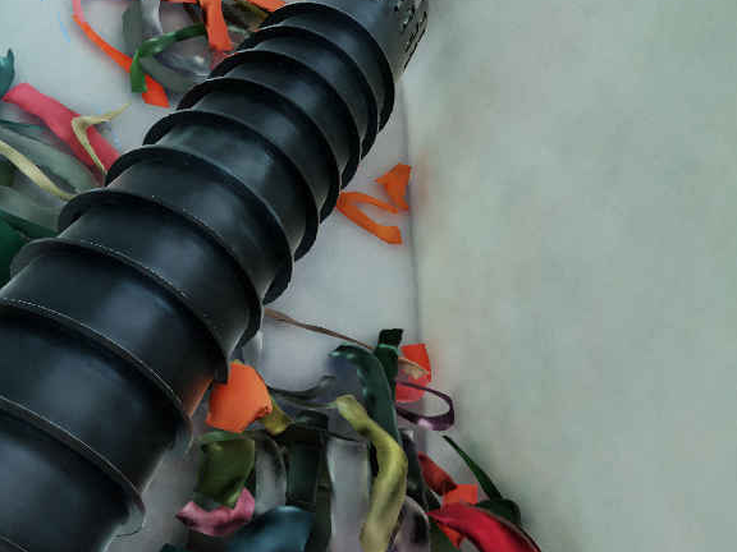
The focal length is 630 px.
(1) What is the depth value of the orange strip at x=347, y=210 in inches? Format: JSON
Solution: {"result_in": 13.8}
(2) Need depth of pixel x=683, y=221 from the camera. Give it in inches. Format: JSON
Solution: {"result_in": 7.9}
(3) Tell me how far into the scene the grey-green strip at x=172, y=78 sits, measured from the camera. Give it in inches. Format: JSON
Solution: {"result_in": 13.2}
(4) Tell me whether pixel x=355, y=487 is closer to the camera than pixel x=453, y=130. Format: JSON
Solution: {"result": true}
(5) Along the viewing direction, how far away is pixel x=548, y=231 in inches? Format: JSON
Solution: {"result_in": 10.3}
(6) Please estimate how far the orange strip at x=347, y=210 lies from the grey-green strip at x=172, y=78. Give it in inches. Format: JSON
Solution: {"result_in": 4.4}
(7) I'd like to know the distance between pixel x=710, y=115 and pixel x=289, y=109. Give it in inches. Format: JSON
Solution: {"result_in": 6.2}
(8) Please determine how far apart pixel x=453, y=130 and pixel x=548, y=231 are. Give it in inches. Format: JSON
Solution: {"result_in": 4.8}
